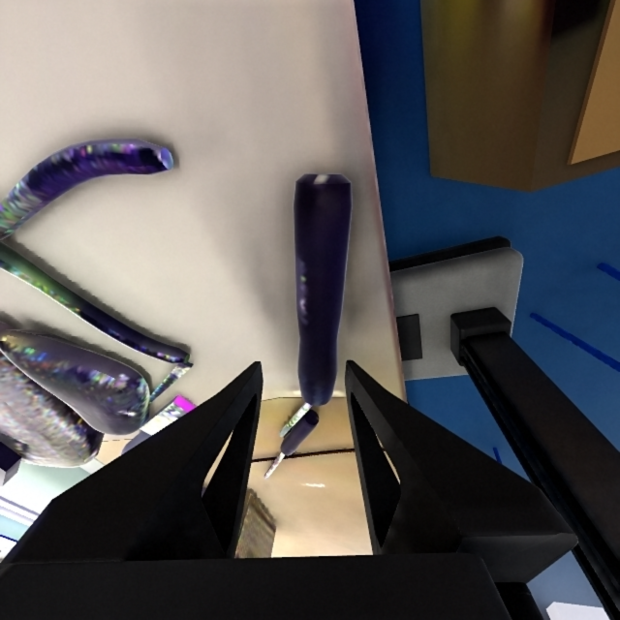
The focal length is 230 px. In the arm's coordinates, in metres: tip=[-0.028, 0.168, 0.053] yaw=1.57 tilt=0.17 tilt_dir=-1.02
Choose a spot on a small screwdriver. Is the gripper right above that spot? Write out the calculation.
Small screwdriver: at (290, 447)
Where the gripper would land: (305, 362)
Offset right in the image ≈ -0.014 m
Offset up in the image ≈ -0.103 m
Image right, in the arm's axes = (cos(yaw), sin(yaw)) = (cos(1.57), sin(1.57)) = (0.001, 1.000)
Image up, in the arm's axes = (-sin(yaw), cos(yaw)) = (-1.000, 0.001)
Move = offset right × image right + offset up × image up = -0.014 × (0.001, 1.000) + (-0.103) × (-1.000, 0.001) = (0.103, -0.014) m
Goal = tip + move = (-0.028, 0.168) + (0.103, -0.014) = (0.075, 0.154) m
Length of the move = √(0.103² + (-0.014)²) = 0.104 m
Lined up (within 0.02 m)? 0.104 ≥ 0.02, so no
